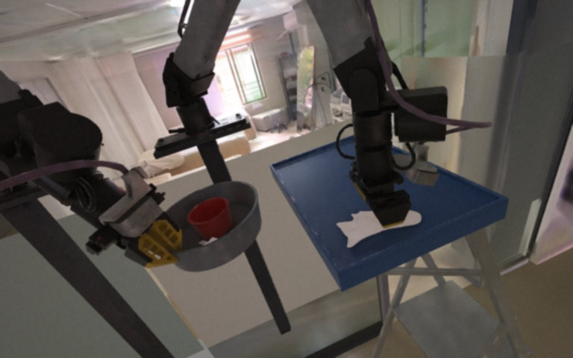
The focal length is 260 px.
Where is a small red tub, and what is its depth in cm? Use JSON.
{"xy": [209, 212], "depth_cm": 46.6}
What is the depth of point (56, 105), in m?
0.28
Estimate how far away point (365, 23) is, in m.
0.32
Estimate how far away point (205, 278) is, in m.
1.25
